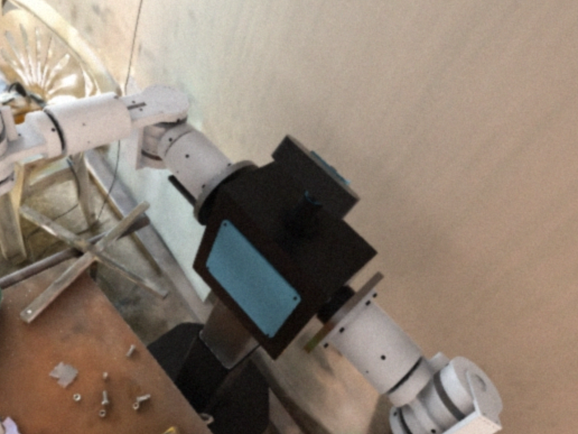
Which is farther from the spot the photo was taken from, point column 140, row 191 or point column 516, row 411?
point column 140, row 191
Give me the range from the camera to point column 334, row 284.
0.71 meters
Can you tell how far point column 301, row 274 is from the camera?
0.71 meters
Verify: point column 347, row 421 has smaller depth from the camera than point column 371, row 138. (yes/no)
no
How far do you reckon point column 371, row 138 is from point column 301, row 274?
0.59 meters
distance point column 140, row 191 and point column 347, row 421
1.49 meters
